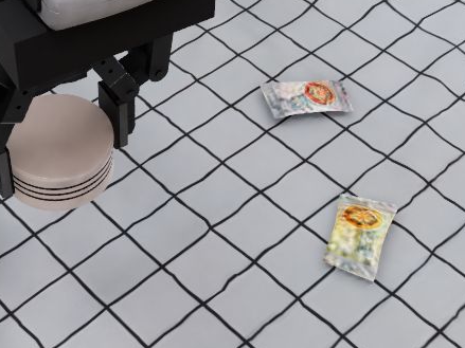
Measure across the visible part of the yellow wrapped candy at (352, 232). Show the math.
Real size ≈ 3.3 cm
Endpoints: (334, 226), (383, 242)
Apparent size = √((383 − 334)² + (242 − 226)²) = 52 px
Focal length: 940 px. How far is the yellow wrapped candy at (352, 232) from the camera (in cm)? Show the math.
Depth = focal length × real size ÷ apparent size = 940 × 3.3 ÷ 52 = 59.7 cm
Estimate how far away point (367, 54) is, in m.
0.783
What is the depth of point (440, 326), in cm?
58.4
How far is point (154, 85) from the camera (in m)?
0.751
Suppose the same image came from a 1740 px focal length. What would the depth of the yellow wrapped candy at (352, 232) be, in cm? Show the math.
Depth = focal length × real size ÷ apparent size = 1740 × 3.3 ÷ 52 = 110.4 cm
